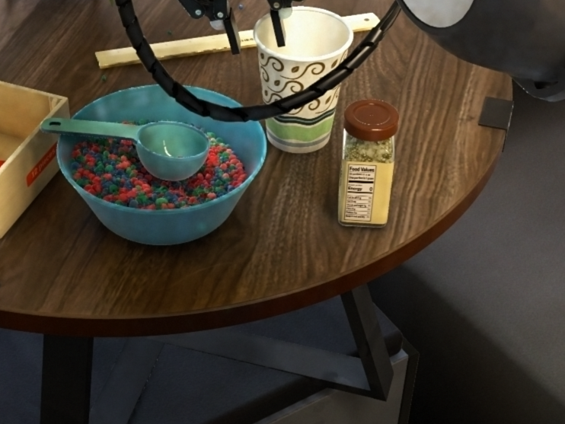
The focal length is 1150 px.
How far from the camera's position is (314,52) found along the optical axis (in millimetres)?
1064

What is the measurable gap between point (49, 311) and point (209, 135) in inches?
8.78

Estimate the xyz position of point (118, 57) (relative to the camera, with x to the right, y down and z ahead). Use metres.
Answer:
(-0.168, -0.158, 1.165)

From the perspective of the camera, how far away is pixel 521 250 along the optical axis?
74.35 inches

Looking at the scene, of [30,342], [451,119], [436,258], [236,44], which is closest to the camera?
[236,44]

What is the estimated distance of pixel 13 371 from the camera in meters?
1.391

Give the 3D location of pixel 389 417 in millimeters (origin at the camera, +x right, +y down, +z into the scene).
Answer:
(142, 274, 1554)

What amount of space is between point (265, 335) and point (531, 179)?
0.759 m

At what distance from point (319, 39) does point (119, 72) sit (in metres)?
0.222

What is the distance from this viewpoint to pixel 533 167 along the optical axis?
204.5 cm

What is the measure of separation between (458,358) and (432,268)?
0.490 ft

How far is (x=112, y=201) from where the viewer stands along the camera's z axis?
3.040 ft

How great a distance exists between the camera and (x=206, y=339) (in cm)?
144.0

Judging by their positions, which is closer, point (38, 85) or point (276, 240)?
point (276, 240)

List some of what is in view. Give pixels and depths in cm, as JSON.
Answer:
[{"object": "blue bowl", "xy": [216, 210], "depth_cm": 92.1}, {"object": "glass container", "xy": [376, 165], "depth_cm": 93.9}, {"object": "teal measuring scoop", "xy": [179, 160], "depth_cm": 93.5}]

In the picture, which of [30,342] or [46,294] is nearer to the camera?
[46,294]

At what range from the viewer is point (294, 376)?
1.403m

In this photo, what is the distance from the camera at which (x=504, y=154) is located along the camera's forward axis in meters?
2.067
